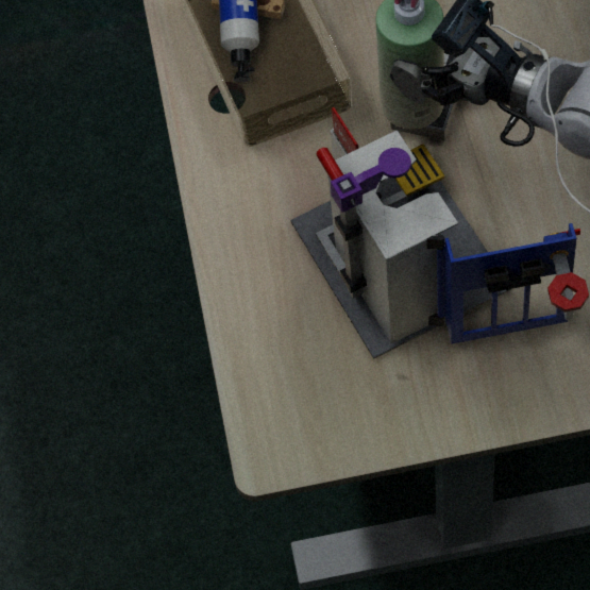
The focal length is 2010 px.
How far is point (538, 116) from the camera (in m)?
2.243
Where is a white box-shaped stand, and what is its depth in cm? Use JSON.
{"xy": [410, 253], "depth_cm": 223.6}
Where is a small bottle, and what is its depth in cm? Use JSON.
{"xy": [235, 24], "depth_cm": 260.5}
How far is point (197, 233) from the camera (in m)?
2.518
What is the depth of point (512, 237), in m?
2.465
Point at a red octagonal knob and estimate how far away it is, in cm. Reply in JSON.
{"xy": [560, 267], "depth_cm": 222.9}
